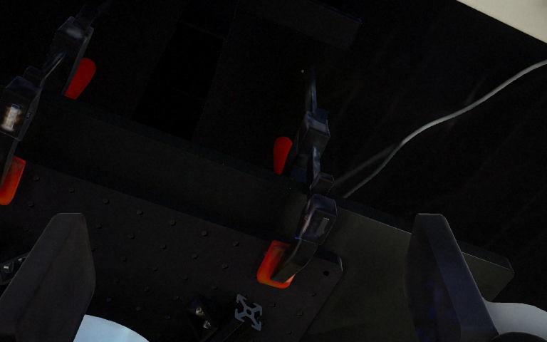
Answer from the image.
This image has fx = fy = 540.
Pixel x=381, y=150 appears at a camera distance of 142cm.
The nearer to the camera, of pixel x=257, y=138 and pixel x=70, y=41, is pixel x=70, y=41.
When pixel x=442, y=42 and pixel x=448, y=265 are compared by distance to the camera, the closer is pixel x=448, y=265.
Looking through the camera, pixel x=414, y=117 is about 137cm away.
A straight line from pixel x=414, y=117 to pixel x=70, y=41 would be 110cm long.
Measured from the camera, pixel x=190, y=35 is 80cm away.
